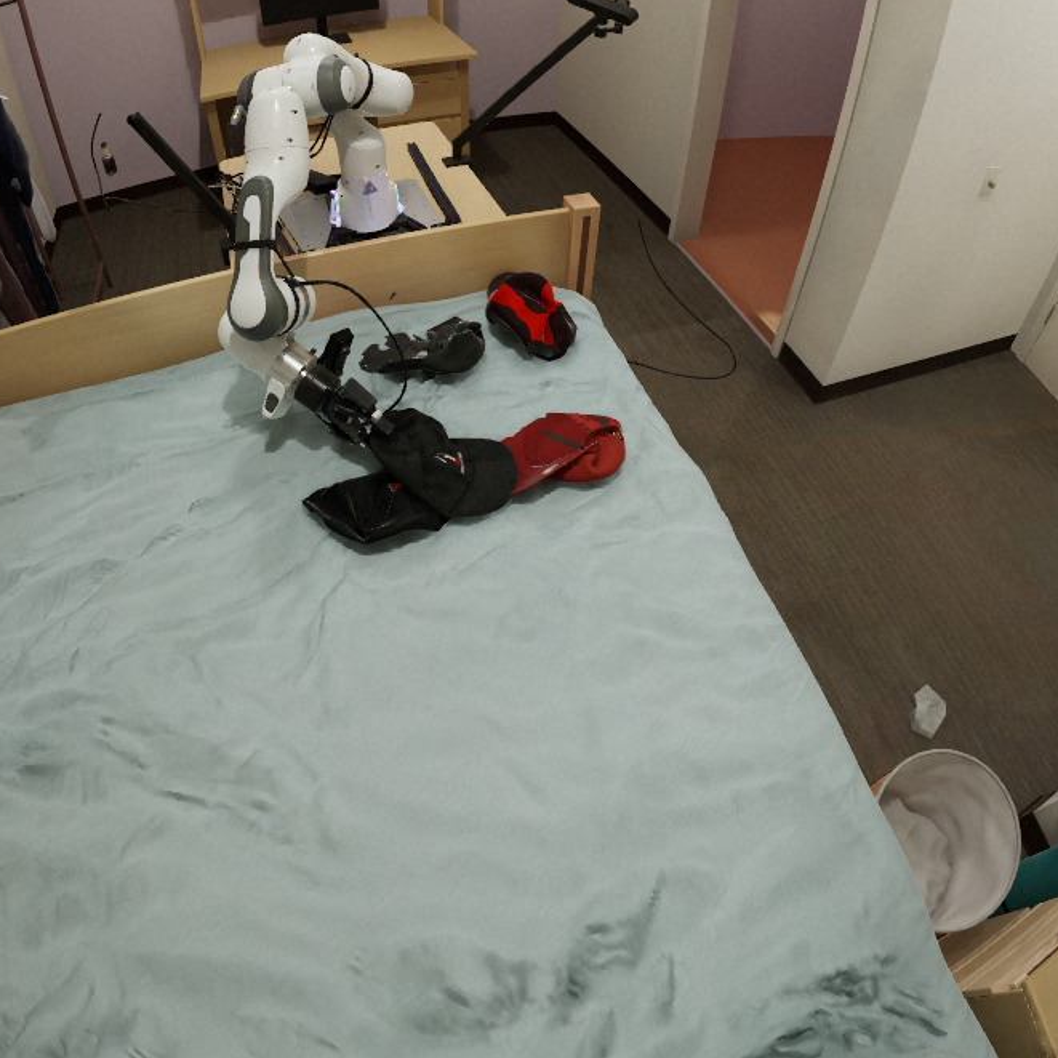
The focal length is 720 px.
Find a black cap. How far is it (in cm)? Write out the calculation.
Location: (460, 484)
Opposite edges: (368, 438), (512, 495)
Size in the image = √((512 − 368)² + (495 − 438)²) = 155 px
Real size ≈ 25.6 cm
Depth = focal length × real size ÷ size in the image = 720 × 25.6 ÷ 155 = 118.9 cm
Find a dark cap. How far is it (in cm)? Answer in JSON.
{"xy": [362, 511], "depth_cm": 114.6}
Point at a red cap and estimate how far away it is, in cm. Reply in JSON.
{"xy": [559, 437], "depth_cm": 129.1}
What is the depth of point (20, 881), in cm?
75.3
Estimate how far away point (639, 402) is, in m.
1.341
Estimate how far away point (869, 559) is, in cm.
200.7
